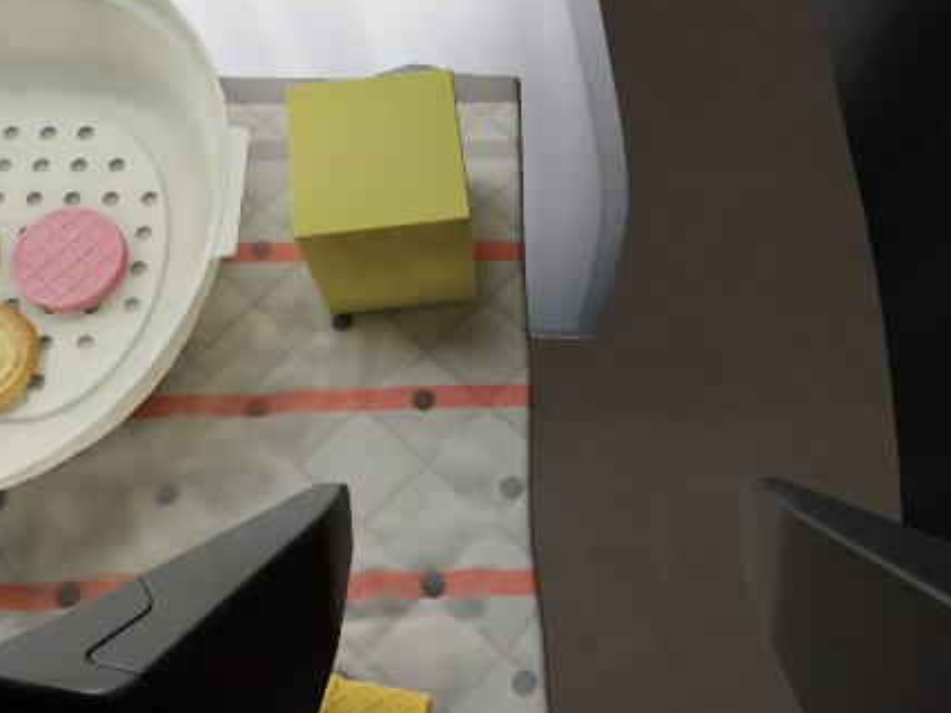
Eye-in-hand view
[request] The pink round cookie located at [65, 281]: how wide (centimeters)? Tell me briefly.
[reply] It measures about 4.4 centimetres.
